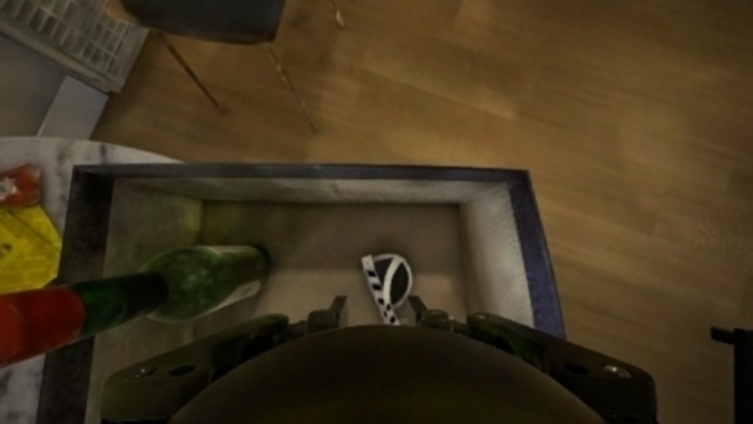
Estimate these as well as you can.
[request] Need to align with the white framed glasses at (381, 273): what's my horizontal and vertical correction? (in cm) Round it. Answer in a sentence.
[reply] The gripper is lined up with the white framed glasses once it moves 0 cm to the right and 1 cm up.
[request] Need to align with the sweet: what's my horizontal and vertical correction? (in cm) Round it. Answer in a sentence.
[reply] The gripper is lined up with the sweet once it moves 35 cm to the left and 9 cm up.
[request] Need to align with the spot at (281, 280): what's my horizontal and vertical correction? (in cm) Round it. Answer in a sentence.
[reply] The gripper is lined up with the spot at (281, 280) once it moves 9 cm to the left and 0 cm up.
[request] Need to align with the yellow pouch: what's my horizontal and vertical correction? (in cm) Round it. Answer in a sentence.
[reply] The gripper is lined up with the yellow pouch once it moves 35 cm to the left and 7 cm up.
